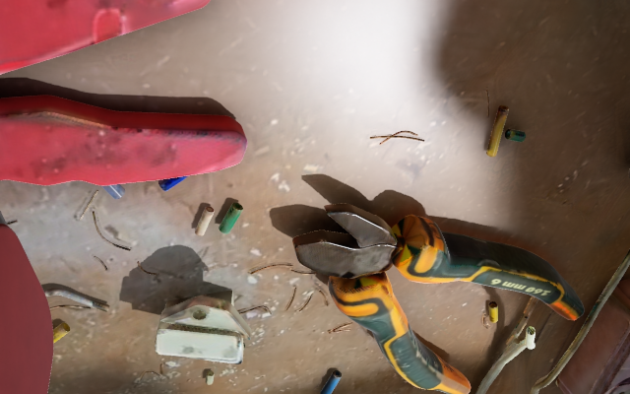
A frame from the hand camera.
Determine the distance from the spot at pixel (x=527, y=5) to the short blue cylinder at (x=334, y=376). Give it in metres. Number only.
0.195
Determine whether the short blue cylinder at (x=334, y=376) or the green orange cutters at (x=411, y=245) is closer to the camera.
green orange cutters
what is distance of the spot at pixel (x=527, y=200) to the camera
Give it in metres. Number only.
0.301
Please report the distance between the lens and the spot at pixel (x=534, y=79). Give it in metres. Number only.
0.257
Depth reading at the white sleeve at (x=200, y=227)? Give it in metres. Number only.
0.251
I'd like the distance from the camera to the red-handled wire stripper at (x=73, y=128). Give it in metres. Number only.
0.201
